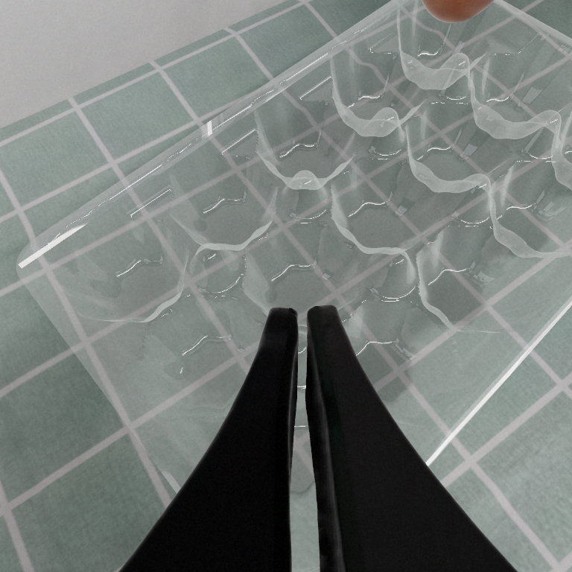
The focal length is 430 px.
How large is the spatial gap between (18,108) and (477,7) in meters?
0.219

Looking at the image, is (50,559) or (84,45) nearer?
(50,559)

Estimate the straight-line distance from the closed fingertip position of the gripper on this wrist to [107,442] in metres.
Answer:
0.097

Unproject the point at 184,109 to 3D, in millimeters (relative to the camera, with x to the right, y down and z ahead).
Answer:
(-52, -91, 220)

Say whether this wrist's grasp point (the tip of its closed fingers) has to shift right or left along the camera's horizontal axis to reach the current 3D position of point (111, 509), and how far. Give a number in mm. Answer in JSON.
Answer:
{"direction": "left", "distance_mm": 63}

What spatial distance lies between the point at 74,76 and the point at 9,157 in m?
0.054

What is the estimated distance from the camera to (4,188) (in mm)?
202

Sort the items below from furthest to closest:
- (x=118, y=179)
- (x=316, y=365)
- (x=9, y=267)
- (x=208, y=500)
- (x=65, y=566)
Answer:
(x=118, y=179), (x=9, y=267), (x=65, y=566), (x=316, y=365), (x=208, y=500)

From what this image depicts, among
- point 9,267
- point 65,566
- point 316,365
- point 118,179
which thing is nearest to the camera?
point 316,365

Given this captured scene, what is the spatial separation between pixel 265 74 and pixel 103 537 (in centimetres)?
22.1

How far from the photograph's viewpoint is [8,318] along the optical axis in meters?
0.174

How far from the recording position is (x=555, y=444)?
0.500 ft

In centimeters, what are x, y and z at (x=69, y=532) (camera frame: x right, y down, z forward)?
(-7.2, 8.2, 14.3)

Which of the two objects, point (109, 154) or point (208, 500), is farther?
point (109, 154)

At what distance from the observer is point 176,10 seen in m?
0.223

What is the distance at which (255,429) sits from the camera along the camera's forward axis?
0.219 feet

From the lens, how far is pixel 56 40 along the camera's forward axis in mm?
202

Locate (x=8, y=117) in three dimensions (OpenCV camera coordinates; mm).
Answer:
(-141, -86, 217)

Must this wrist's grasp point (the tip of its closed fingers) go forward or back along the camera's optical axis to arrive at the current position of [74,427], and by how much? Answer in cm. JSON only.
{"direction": "forward", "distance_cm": 5.3}

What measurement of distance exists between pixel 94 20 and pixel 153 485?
0.209 meters

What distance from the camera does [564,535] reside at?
140mm

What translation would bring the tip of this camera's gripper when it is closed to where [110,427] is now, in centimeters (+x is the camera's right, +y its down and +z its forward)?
(-6.8, 4.1, 5.3)

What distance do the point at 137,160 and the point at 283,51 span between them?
102 mm

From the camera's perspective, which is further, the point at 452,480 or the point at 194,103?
the point at 194,103

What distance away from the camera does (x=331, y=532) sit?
62mm

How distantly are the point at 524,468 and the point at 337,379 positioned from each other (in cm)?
11.4

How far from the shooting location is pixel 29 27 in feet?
0.629
